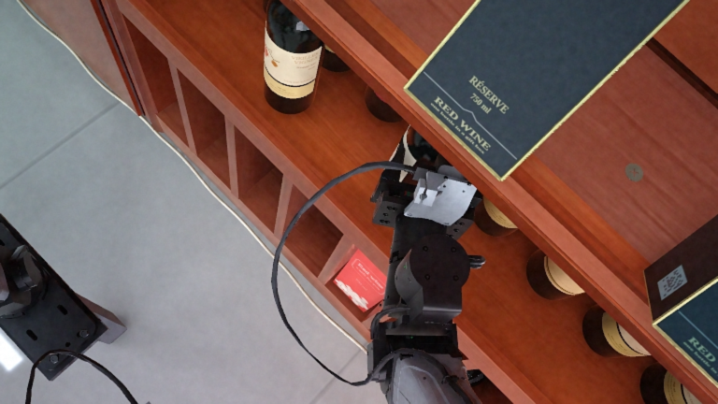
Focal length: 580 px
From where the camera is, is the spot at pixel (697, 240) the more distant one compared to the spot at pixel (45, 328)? no
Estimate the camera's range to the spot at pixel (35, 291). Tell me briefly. The spot at pixel (35, 291) is at a depth of 64 centimeters.
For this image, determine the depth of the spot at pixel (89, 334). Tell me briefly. The distance between the lens and the spot at pixel (89, 334) is 66 centimeters.
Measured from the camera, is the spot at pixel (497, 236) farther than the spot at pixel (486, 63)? yes
